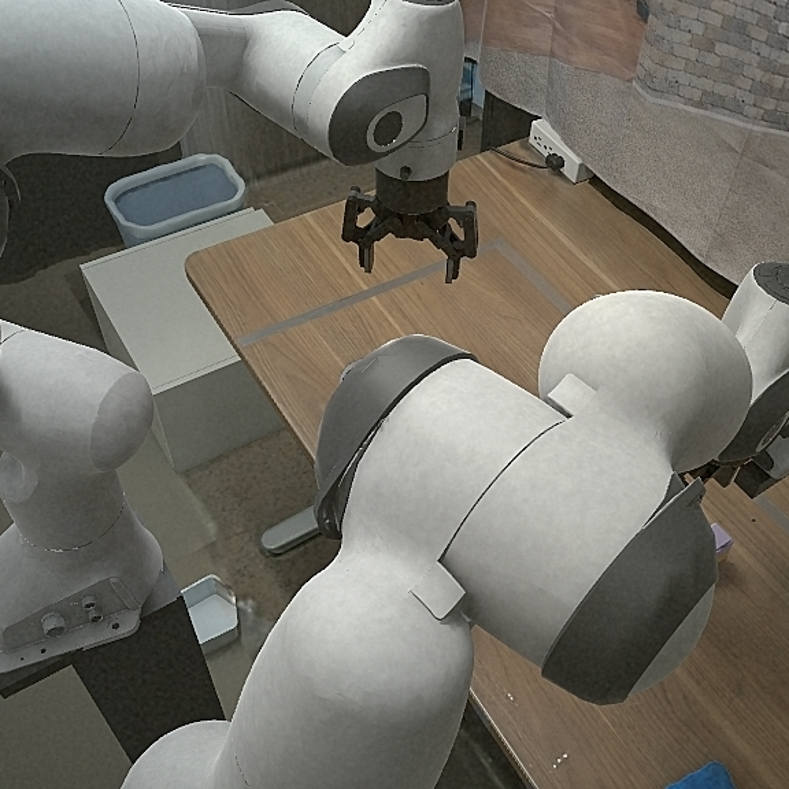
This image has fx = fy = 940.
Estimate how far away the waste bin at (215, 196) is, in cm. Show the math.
True size ≈ 33.9 cm
Edge pixels: (112, 217), (238, 175)
Apparent size = √((238 - 112)² + (217 - 175)²) = 133 px
Distance = focal length · true size / apparent size = 940 · 33.9 / 133 = 239.6 cm
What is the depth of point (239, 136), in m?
2.778
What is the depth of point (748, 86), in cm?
125.8
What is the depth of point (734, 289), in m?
1.480
